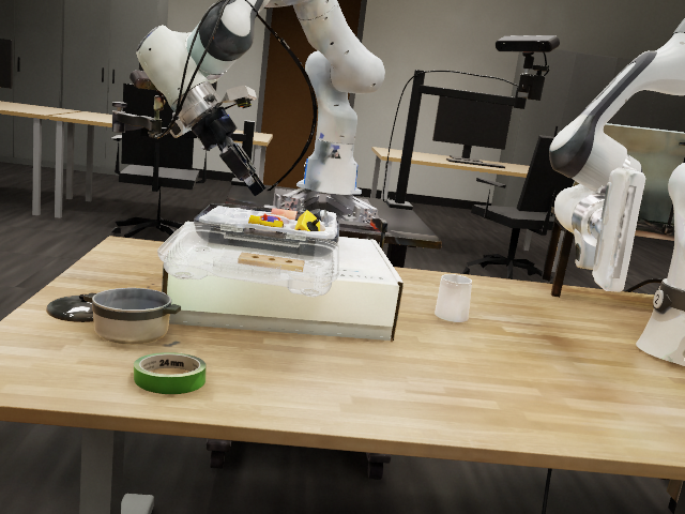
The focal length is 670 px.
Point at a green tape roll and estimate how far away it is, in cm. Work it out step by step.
Pixel: (164, 383)
Edge pixels: (134, 373), (206, 373)
Span in pixels = 206 - 134 = 72 px
Real span ~ 9.9 cm
Distance from the camera = focal length * real span / span in pixels = 670 * 9.9 / 72 = 92.1 cm
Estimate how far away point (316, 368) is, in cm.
106.8
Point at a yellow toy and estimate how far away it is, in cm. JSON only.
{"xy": [303, 221], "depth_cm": 131.9}
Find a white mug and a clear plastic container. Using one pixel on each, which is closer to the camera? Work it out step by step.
White mug: at (454, 311), depth ~ 137.4 cm
Clear plastic container: at (181, 251), depth ~ 118.8 cm
Compare the depths: 118.8 < 137.4
Answer: clear plastic container
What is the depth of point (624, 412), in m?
1.053
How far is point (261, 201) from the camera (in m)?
2.010
